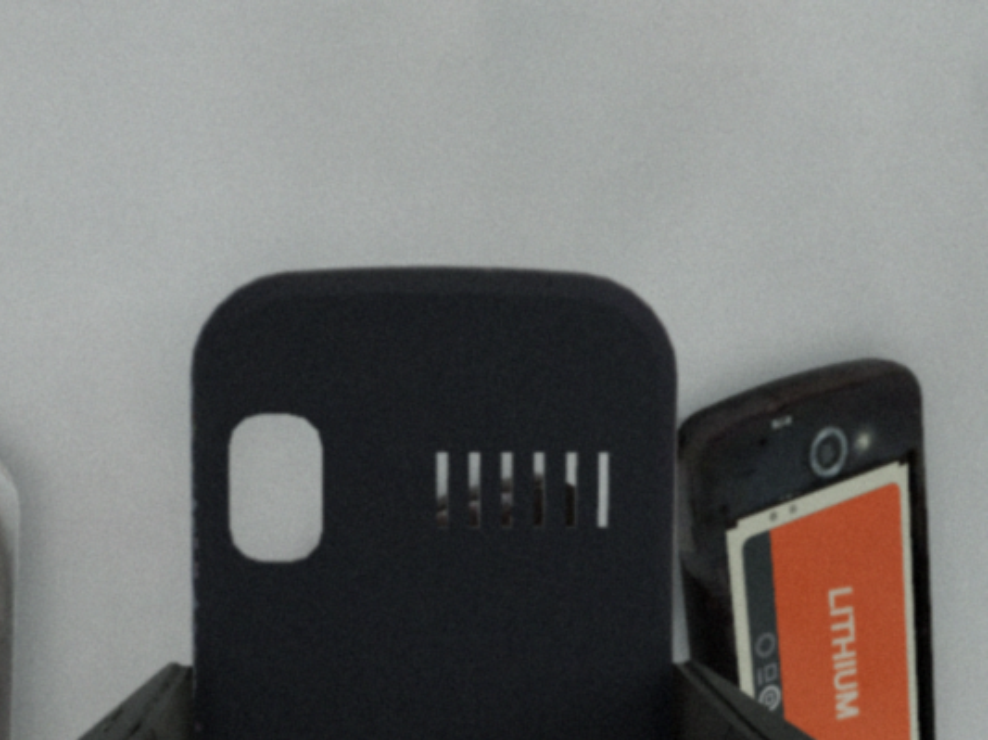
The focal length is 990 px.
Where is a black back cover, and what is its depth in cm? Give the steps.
Pixel: (468, 381)
Edge pixels: (190, 503), (676, 503)
Span in the image = 676 - 190 = 486 px
Real span ≈ 5.1 cm
Depth = focal length · real span / span in the image = 990 · 5.1 / 486 = 10.4 cm
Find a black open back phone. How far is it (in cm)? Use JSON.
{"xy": [812, 449], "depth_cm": 21.9}
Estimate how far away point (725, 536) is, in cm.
21.3
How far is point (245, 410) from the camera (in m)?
0.103
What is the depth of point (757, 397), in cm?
21.5
